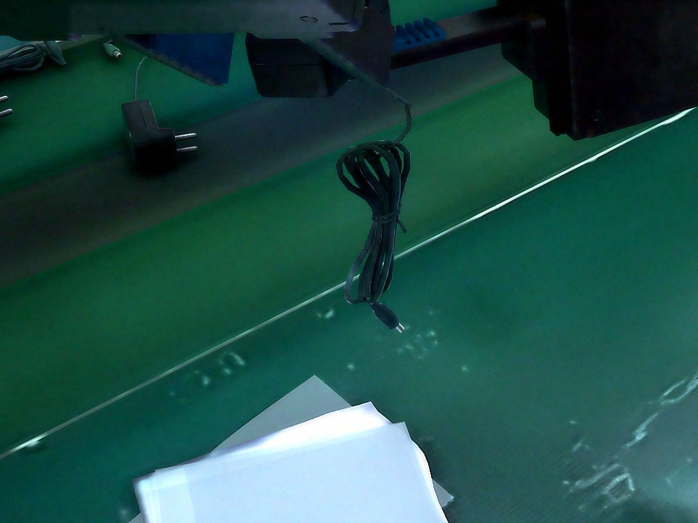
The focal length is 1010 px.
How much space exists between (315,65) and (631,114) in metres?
0.152

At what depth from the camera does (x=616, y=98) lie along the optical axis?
0.426 meters

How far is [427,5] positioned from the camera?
107.7 cm

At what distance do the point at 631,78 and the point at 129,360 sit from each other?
41.8 centimetres

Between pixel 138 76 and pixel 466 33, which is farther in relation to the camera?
pixel 138 76

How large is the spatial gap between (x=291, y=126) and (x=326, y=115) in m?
0.036

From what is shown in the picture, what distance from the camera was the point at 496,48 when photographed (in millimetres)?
1026

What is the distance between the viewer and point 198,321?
2.415 feet

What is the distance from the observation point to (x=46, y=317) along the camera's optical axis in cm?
73.0

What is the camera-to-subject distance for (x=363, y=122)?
921 mm

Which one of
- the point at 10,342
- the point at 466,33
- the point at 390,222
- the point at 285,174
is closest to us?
the point at 466,33

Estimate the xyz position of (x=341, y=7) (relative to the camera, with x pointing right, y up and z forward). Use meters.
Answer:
(-0.002, 0.062, 0.247)

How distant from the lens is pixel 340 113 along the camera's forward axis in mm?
929

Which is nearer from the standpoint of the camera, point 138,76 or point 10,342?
point 10,342

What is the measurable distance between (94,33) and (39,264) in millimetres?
506

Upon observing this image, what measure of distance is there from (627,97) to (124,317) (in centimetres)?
43.0

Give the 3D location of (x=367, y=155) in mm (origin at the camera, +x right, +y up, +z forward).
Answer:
(9, 54, 511)

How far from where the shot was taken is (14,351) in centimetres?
70.6

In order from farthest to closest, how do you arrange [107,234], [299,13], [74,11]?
1. [107,234]
2. [74,11]
3. [299,13]

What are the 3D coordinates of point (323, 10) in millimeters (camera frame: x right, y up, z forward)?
(-6, 61, 244)

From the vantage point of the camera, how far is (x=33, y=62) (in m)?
0.940

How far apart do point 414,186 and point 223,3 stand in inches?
24.32

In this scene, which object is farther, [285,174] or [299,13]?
[285,174]
